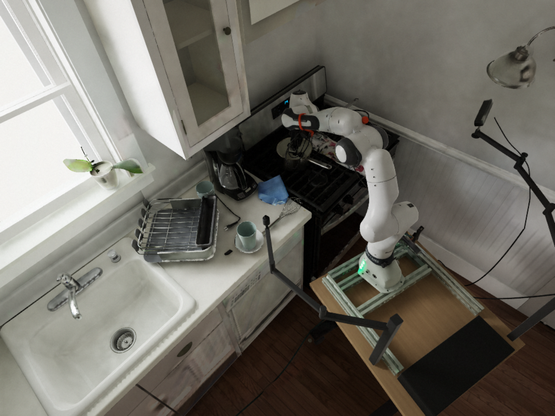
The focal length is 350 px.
Input: What's the camera depth reading for the black stove grate at <330, 199>, in feet?
Output: Approx. 5.9 ft.
Input: camera to the potted plant at <102, 171> longer than camera to the blue cloth at <268, 193>? Answer yes or no.
Output: No.
Input: how far is it the spot at <73, 312> to the potted plant at <102, 171>
Answer in feet.
Output: Approx. 1.9 ft.
Input: Which one is more distant from the lens: the mint cup at <244, 228> or the spot at <343, 76>?
Output: The spot at <343, 76>.
Input: Who is nearer to the camera, the spot at <337, 385> or the dish rack at <181, 229>?
Output: The dish rack at <181, 229>.
Input: Checking: how far is the mint cup at <244, 228> from the spot at <481, 320>, in feet?
Output: Approx. 3.5 ft.
